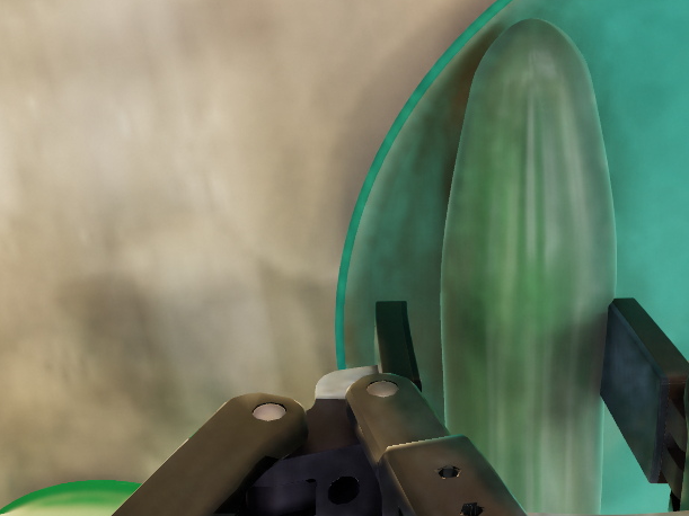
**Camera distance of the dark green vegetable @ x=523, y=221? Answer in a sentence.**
The dark green vegetable @ x=523, y=221 sits about 0.152 meters away.

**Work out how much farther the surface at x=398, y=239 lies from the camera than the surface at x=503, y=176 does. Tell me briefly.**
Just about 0.036 meters.

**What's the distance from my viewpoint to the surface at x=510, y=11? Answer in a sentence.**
It's roughly 0.162 meters from the lens.

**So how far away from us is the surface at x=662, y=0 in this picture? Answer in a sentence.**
It's about 0.169 meters away.

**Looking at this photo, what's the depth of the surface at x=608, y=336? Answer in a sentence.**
It's roughly 0.163 meters from the lens.

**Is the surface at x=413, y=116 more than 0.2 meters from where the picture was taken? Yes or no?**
no

